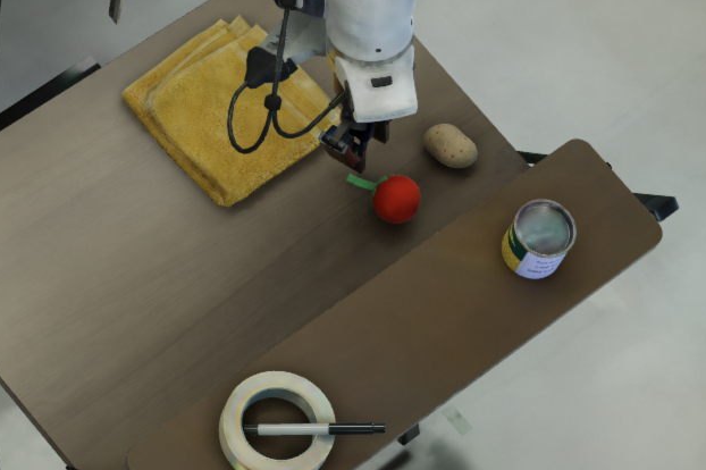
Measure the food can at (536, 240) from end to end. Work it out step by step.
True size ≈ 8.4 cm
Edges: (516, 272), (560, 205)
Size in pixels = sqrt((560 - 516)^2 + (272 - 205)^2) = 80 px
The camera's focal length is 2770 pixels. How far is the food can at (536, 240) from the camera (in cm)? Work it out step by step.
Depth = focal length * true size / size in pixels = 2770 * 8.4 / 80 = 290.9 cm
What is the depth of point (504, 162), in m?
3.07
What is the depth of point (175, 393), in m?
2.87
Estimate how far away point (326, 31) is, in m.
2.75
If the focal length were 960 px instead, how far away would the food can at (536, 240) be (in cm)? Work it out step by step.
Depth = focal length * true size / size in pixels = 960 * 8.4 / 80 = 100.8 cm
